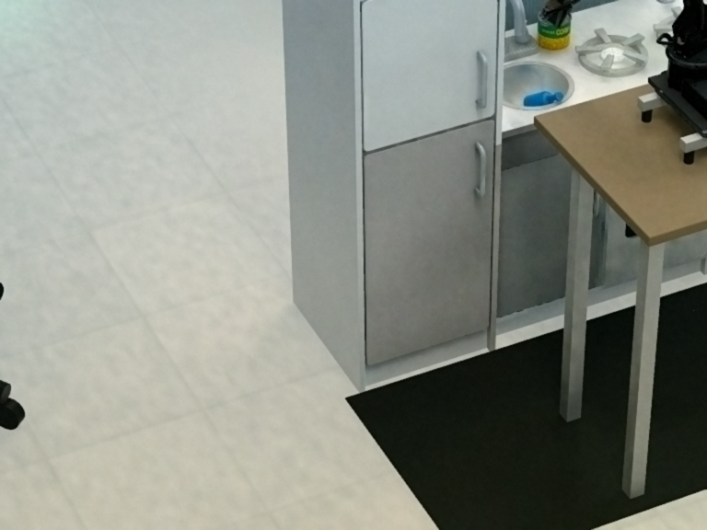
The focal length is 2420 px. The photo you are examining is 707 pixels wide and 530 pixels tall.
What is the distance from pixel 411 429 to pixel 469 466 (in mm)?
144

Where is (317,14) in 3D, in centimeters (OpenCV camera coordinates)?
(-6.3, -43.7, 421.6)

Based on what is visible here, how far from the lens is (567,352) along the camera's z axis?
4401 mm

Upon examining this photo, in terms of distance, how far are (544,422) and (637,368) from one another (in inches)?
15.16

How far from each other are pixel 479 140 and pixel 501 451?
57.4 cm

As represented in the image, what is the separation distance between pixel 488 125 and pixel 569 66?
291 millimetres

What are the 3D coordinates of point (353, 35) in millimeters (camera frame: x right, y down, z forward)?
(-1, -387, 4085)

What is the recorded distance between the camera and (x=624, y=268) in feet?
15.444

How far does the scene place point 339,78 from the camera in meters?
4.203

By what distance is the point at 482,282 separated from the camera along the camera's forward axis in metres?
4.545

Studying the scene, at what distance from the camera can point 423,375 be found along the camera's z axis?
4.601 m

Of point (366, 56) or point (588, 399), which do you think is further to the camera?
point (588, 399)

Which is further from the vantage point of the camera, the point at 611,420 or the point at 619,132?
the point at 611,420

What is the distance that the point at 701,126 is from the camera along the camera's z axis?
4.110m

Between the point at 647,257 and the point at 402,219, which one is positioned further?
the point at 402,219

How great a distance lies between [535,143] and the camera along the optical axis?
4.434 metres

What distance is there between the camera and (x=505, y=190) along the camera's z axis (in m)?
4.469
